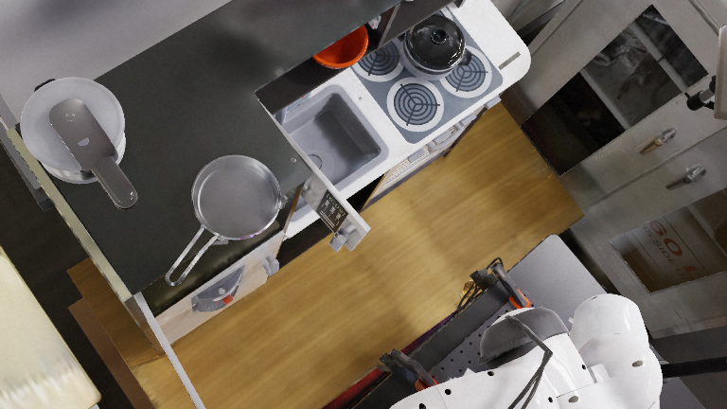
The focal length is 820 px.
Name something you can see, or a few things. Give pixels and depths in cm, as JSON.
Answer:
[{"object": "black pot lid", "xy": [437, 44], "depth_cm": 160.1}, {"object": "grey pot", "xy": [409, 62], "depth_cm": 162.3}, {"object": "metal pan", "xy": [221, 202], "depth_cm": 113.9}]

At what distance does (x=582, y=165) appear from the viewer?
90.82 inches

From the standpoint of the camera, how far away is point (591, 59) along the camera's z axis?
2.01 meters

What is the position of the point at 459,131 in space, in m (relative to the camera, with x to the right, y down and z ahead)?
(0.209, -0.159, 1.776)

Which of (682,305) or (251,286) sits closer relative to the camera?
(251,286)

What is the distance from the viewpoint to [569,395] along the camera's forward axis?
0.89m

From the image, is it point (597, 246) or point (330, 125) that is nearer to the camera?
point (330, 125)

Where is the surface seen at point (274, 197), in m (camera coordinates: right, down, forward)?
(-0.125, -0.010, 1.151)

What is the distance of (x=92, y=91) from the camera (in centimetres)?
105.6

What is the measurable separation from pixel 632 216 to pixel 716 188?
0.35 meters

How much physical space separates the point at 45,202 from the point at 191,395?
4.372 ft

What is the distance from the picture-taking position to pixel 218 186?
1144mm

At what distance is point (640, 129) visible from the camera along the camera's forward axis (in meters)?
2.01

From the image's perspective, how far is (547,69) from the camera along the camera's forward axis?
2.18 meters

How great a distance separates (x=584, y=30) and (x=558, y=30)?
0.300ft

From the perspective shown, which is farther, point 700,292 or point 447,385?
point 700,292

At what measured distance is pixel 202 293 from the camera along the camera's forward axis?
1.45 m

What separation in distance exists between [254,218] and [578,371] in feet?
1.59
